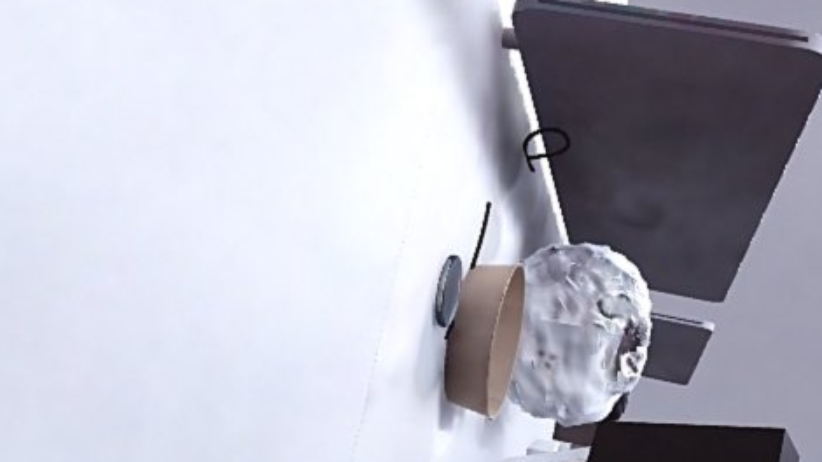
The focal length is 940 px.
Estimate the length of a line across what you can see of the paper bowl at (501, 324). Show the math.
Actual span ≈ 16.8 cm
Edges: (467, 409), (503, 264)
Apparent span = sqrt((503 - 467)^2 + (409 - 264)^2) = 149 px
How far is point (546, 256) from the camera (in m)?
1.375
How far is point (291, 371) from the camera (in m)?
0.606
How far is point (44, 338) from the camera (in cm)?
35.9
